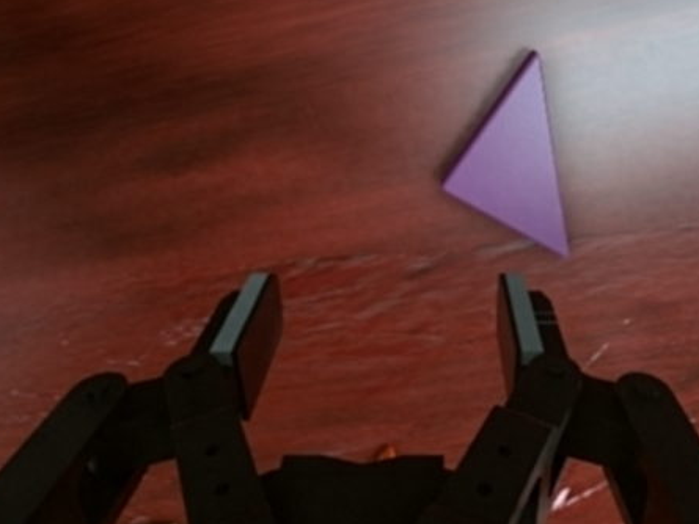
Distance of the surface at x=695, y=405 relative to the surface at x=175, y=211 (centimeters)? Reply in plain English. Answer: Straight-line distance, the surface at x=175, y=211 to the surface at x=695, y=405: 28.0 centimeters.
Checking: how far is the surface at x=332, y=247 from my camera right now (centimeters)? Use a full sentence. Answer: The depth of the surface at x=332, y=247 is 27.3 centimeters.
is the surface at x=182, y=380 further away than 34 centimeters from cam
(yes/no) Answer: No
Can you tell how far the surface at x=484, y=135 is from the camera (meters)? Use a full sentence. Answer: The surface at x=484, y=135 sits 0.226 meters from the camera.
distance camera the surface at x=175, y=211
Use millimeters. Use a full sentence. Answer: In camera coordinates, the surface at x=175, y=211 has a depth of 272 millimeters.
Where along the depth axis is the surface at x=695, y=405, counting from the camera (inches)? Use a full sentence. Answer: The camera sees the surface at x=695, y=405 at a depth of 11.9 inches.
